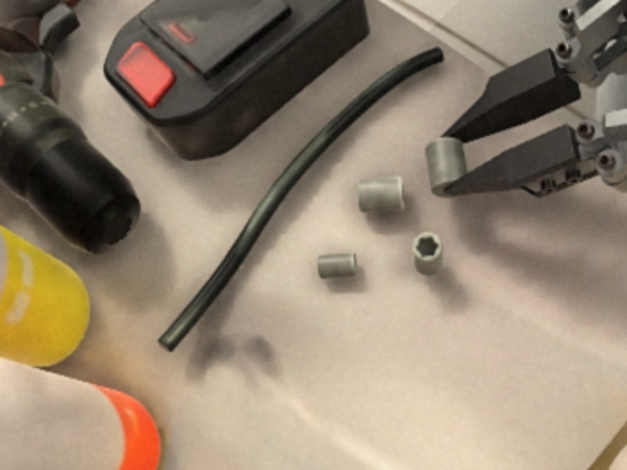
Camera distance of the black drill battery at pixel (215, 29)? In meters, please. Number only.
0.266
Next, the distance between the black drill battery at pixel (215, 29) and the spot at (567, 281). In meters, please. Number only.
0.178
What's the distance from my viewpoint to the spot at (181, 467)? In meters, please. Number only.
0.250
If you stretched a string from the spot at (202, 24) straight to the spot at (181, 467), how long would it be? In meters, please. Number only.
0.185
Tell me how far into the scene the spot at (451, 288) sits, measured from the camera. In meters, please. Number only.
0.254
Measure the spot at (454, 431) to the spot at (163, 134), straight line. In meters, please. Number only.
0.170
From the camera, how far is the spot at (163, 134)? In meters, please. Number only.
0.274
